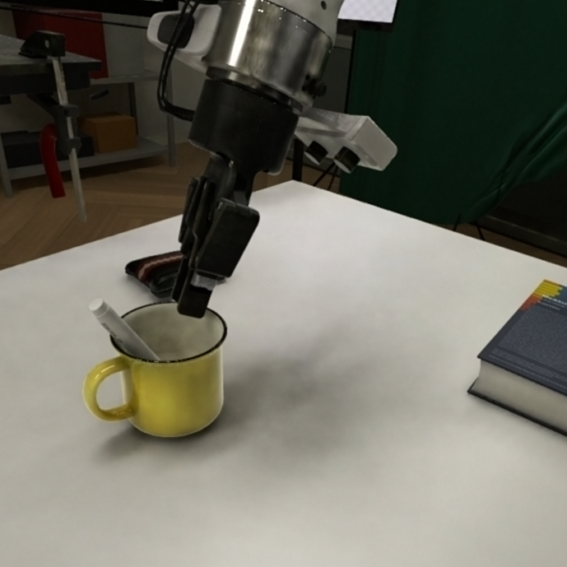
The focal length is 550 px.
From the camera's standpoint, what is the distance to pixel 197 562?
0.369 meters

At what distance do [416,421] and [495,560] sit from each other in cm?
15.1

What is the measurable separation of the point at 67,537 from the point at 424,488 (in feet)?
0.901

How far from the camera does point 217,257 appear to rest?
401mm

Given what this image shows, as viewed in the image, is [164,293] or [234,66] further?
[164,293]

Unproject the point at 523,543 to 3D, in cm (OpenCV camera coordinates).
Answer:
(18.2, 19.7, 39.2)

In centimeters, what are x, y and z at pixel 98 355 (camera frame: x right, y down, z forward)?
(-19.2, 7.7, 57.7)

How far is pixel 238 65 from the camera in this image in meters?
0.385

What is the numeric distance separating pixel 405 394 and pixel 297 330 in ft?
0.510

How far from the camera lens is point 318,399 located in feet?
1.743

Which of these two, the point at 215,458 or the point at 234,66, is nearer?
the point at 234,66

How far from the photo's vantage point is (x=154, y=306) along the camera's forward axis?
504 millimetres

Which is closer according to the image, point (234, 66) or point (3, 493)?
point (234, 66)

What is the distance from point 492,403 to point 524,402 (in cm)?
3.1

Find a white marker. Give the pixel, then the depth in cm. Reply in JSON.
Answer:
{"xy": [110, 319], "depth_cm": 42.8}

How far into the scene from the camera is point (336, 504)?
0.419 meters

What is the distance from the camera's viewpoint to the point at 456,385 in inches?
22.12

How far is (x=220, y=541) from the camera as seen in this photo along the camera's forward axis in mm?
385

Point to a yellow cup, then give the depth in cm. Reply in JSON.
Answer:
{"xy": [181, 397], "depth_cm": 45.2}
